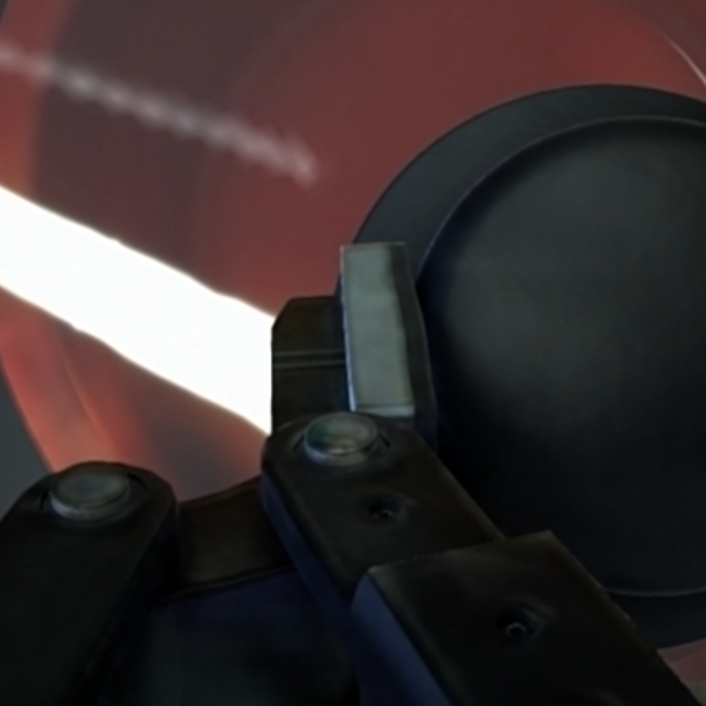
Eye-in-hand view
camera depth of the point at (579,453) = 14.8 centimetres
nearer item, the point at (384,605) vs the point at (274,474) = the point at (384,605)
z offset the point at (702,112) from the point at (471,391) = 2.6 centimetres
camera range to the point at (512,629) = 9.4 centimetres
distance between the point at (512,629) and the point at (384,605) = 0.7 centimetres
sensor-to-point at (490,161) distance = 17.3 centimetres
